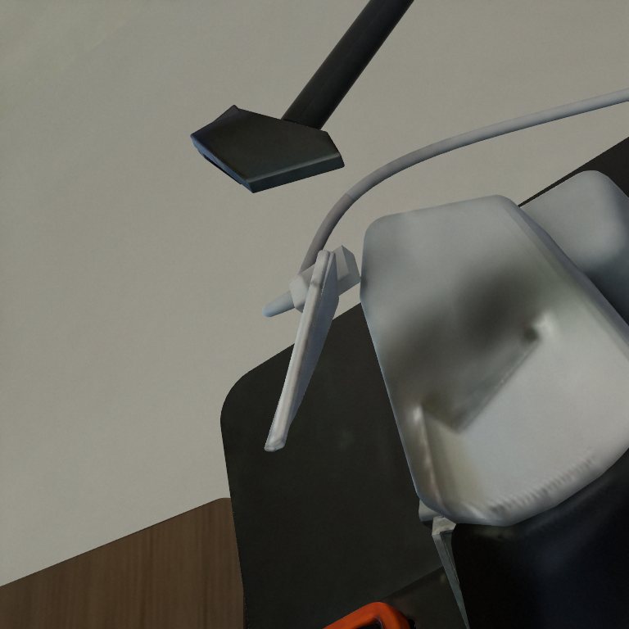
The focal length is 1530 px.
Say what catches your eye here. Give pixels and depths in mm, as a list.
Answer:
- white cable (544,115): 535 mm

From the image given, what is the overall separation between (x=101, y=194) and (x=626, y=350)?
5.805 ft

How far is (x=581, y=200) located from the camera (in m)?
0.48

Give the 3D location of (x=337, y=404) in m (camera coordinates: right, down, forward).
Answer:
(0.009, 0.036, 0.606)

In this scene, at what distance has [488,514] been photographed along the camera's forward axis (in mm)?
419

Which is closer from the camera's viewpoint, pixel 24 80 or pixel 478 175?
pixel 478 175

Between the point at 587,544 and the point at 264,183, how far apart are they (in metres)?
0.14

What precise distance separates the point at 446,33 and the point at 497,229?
55.33 inches

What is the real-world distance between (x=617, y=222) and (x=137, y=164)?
168.2 cm

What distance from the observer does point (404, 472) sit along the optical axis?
0.57 meters

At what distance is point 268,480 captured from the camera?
0.61 metres

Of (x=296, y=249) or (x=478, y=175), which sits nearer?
(x=478, y=175)

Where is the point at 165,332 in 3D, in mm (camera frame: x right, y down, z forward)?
(-185, 23, 1905)

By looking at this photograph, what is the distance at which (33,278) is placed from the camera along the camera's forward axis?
7.036 feet

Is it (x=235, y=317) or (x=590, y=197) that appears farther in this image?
(x=235, y=317)

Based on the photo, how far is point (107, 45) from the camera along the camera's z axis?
2301mm

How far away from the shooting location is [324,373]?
619mm

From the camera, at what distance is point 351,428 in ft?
1.95
